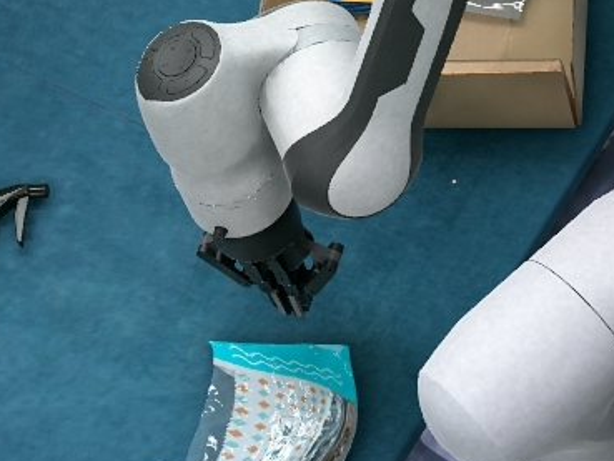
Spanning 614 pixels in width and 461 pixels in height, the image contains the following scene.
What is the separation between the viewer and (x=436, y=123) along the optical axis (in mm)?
1926

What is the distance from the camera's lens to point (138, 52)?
2.029 metres

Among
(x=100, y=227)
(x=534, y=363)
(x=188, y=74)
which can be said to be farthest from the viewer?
(x=100, y=227)

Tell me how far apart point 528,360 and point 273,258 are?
1.231 ft

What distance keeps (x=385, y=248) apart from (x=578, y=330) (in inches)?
19.89

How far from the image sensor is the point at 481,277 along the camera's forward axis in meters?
1.863

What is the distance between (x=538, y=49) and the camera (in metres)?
1.946

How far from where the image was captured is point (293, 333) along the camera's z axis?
1.873m

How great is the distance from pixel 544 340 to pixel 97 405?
596 mm

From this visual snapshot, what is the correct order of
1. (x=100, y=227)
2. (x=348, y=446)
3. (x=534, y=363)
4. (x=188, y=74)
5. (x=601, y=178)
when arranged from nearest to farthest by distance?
1. (x=534, y=363)
2. (x=188, y=74)
3. (x=348, y=446)
4. (x=100, y=227)
5. (x=601, y=178)

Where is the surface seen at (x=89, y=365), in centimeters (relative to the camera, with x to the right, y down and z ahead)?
(-19.7, 12.2, 189.6)

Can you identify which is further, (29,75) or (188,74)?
(29,75)

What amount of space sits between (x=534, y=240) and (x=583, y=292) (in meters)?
0.467

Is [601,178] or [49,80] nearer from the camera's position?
[49,80]

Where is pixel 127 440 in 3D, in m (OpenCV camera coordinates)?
(-0.159, 0.185, 1.858)

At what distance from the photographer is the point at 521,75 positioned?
1824 mm

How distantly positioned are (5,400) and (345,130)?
0.549m

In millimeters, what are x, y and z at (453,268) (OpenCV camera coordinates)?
(130, 34, 1871)

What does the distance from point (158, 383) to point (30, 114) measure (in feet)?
1.042

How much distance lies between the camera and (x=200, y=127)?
5.070 ft

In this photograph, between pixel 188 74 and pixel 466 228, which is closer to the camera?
pixel 188 74

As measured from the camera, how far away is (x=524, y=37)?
6.410 feet

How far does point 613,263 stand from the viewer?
1411 mm
